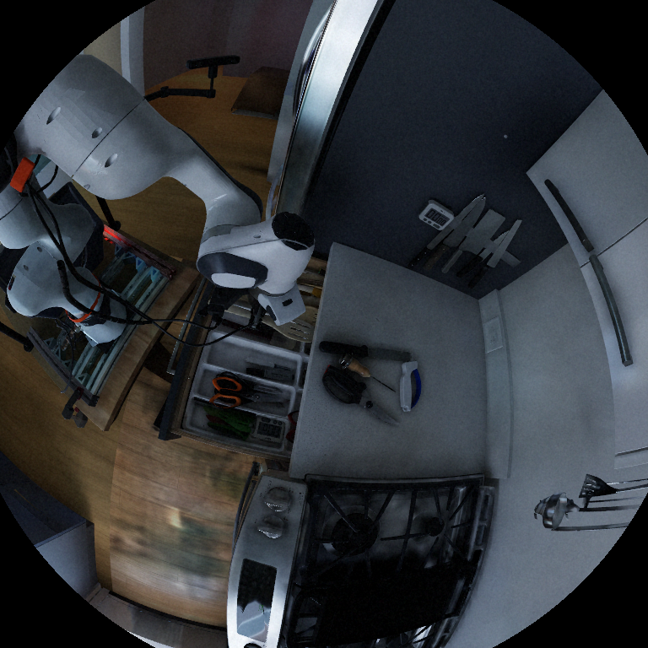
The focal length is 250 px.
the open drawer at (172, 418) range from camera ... 20.0 inches.
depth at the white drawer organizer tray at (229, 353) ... 27.2 inches.
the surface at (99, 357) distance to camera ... 21.9 inches.
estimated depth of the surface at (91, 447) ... 36.0 inches.
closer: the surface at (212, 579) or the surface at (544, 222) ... The surface at (544, 222).
